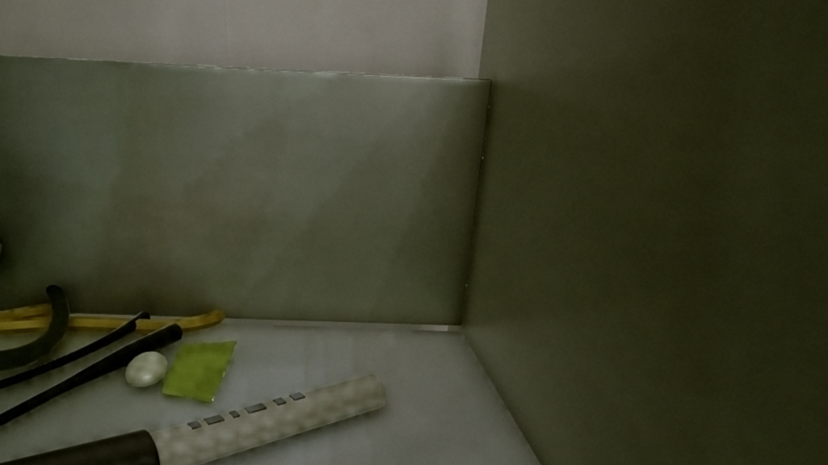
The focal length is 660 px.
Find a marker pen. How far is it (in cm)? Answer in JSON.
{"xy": [364, 397], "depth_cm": 21.5}
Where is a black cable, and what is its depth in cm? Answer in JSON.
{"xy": [9, 361], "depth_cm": 21.5}
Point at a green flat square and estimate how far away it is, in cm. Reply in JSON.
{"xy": [208, 367], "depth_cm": 24.1}
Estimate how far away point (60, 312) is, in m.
0.262
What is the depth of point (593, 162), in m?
0.169
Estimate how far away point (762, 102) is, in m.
0.108
